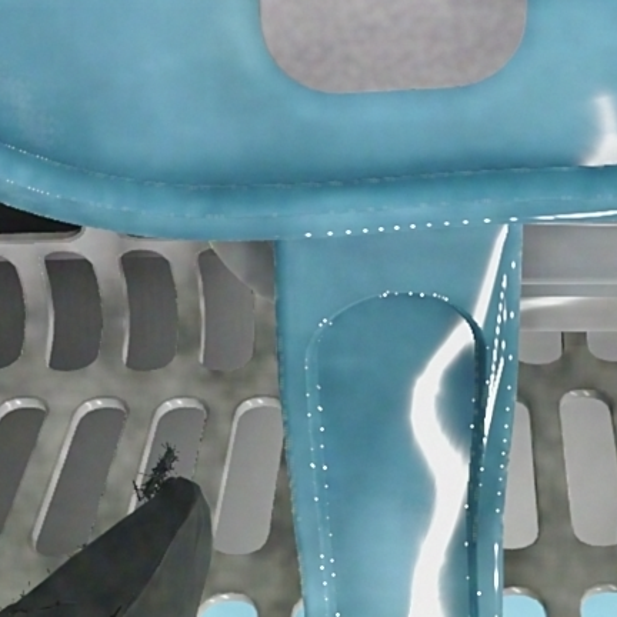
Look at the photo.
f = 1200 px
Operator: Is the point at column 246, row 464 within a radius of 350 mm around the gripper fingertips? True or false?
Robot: True.
